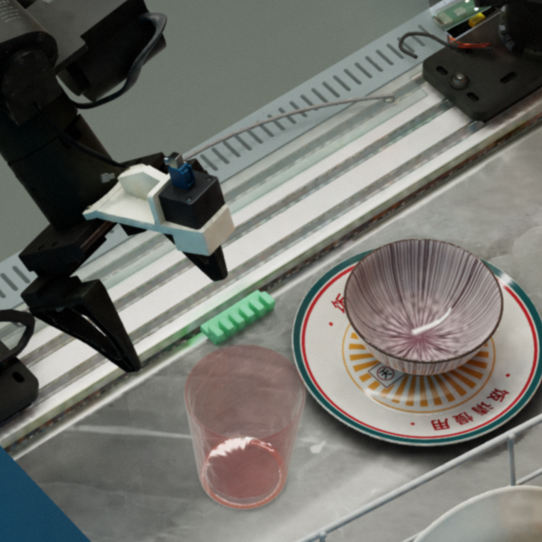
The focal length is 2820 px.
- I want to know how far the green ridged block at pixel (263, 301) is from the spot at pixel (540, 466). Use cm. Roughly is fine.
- 24cm
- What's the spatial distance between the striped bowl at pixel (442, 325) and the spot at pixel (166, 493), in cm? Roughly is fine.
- 24cm
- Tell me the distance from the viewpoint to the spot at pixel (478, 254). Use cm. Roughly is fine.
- 207cm
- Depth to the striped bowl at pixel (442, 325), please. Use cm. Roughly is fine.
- 200cm
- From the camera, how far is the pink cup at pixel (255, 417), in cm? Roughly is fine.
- 194cm
